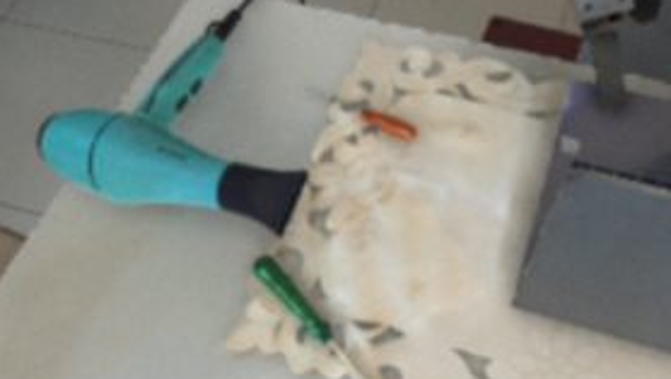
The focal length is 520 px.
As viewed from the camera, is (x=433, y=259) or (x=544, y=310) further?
(x=433, y=259)

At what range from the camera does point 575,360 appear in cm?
42.5

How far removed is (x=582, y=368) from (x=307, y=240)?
287 mm

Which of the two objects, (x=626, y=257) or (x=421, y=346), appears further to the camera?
(x=421, y=346)

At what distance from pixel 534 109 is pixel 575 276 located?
263 millimetres

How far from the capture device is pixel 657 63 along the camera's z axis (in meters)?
0.681

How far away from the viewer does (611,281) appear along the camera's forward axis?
329 mm

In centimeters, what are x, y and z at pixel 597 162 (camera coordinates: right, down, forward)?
(25.3, -2.6, 46.8)

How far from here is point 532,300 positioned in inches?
16.32

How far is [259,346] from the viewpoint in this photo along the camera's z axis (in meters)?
0.490

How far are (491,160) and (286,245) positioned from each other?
0.755 feet

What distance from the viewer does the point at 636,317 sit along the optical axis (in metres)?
0.364

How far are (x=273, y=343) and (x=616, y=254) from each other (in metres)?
0.315

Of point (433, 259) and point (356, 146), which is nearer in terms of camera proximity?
point (433, 259)

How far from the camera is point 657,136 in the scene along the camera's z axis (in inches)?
18.15

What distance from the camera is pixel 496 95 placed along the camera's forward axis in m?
0.568

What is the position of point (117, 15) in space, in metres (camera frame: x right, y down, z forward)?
(-0.700, -0.568, 1.898)

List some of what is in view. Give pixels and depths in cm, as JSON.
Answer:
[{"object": "cream cloth", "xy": [435, 220], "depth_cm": 51.3}, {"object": "teal hair dryer", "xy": [170, 165], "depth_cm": 51.5}, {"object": "orange handled screwdriver", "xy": [387, 124], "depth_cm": 55.5}, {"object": "green handled screwdriver", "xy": [276, 276], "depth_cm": 49.7}]
